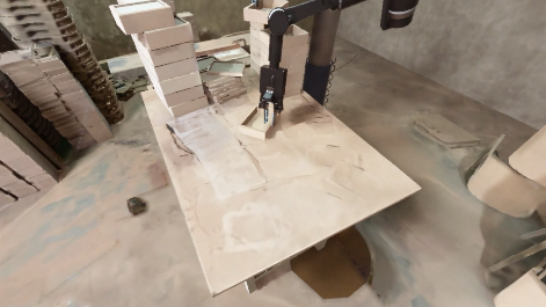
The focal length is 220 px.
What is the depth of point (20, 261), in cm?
140.0
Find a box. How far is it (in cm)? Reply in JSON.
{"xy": [159, 12], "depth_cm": 76.9}
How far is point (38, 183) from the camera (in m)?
1.711
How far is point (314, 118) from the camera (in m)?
1.050
